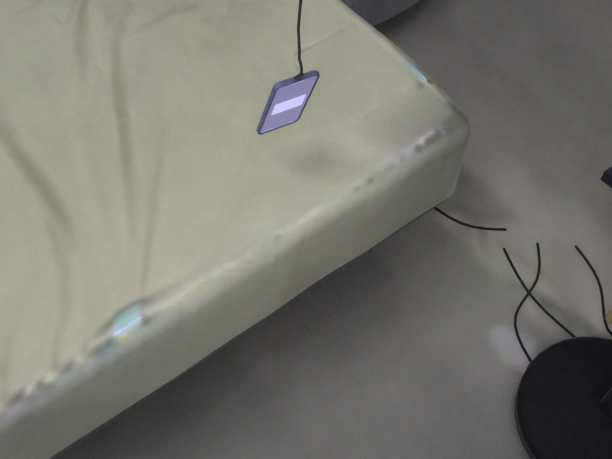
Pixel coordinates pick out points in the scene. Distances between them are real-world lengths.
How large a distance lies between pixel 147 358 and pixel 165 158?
37.1 centimetres

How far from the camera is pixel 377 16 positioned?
2.287 m

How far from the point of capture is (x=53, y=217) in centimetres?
149.7

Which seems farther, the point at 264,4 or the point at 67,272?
the point at 264,4

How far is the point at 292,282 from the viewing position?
63.64 inches

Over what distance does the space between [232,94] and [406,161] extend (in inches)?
14.36

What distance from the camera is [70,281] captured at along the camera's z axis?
4.694 feet

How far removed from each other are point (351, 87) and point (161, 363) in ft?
2.101

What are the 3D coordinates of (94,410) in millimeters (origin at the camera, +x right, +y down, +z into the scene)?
(-369, 315, 1475)

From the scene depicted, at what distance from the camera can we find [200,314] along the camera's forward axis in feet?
4.812

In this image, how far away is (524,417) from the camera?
176.7 centimetres

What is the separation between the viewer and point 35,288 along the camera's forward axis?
4.666ft

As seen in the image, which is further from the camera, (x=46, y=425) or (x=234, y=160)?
(x=234, y=160)

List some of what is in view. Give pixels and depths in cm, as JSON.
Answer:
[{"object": "smartphone", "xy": [282, 114], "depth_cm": 142.6}]

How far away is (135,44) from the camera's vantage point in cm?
171.6

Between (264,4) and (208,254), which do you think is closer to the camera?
(208,254)

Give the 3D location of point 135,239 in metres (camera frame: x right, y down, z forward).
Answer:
(-0.297, 0.017, 1.476)

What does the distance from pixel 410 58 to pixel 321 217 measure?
0.418 meters
